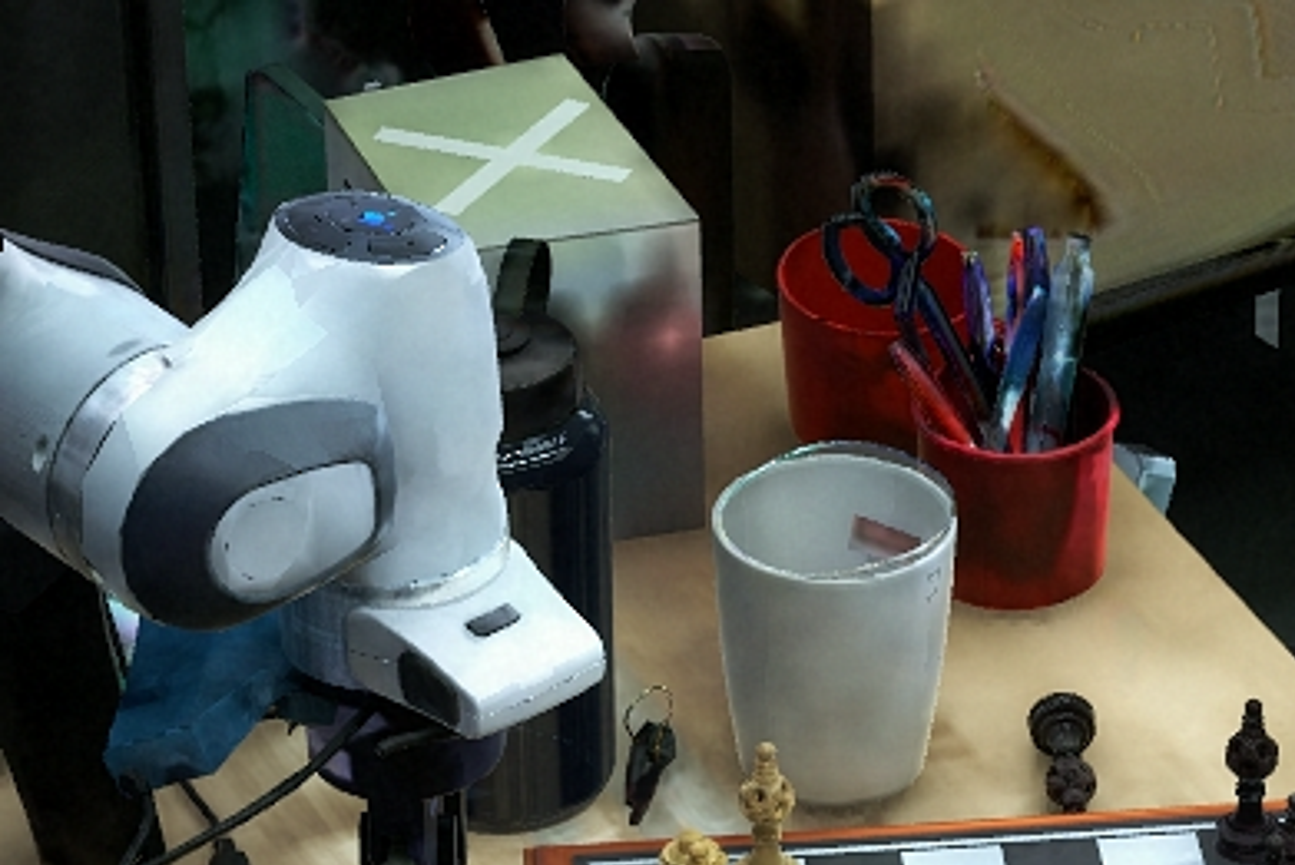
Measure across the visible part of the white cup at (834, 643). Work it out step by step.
Actual size ≈ 15.1 cm
Endpoints: (834, 441), (834, 807)
Size in the image = 807 - 441 = 366 px
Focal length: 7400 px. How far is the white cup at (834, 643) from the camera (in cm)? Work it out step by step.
Distance = focal length · actual size / size in the image = 7400 · 15.1 / 366 = 305.3 cm
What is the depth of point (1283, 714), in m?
3.10
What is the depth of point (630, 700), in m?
3.10
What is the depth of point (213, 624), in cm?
264.2
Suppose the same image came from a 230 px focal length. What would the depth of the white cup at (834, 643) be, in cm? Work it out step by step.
Distance = focal length · actual size / size in the image = 230 · 15.1 / 366 = 9.5 cm
